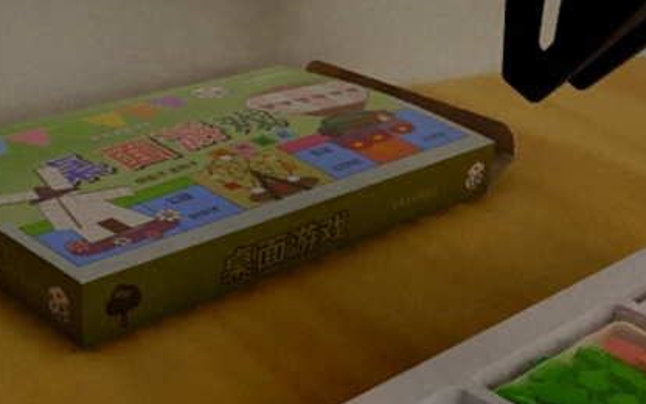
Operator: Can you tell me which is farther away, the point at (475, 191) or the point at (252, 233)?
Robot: the point at (475, 191)
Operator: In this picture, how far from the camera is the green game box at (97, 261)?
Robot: roughly 294 millimeters
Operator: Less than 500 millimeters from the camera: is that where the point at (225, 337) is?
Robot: yes
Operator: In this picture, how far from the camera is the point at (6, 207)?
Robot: roughly 322 millimeters
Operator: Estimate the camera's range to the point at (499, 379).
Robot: roughly 276 millimeters
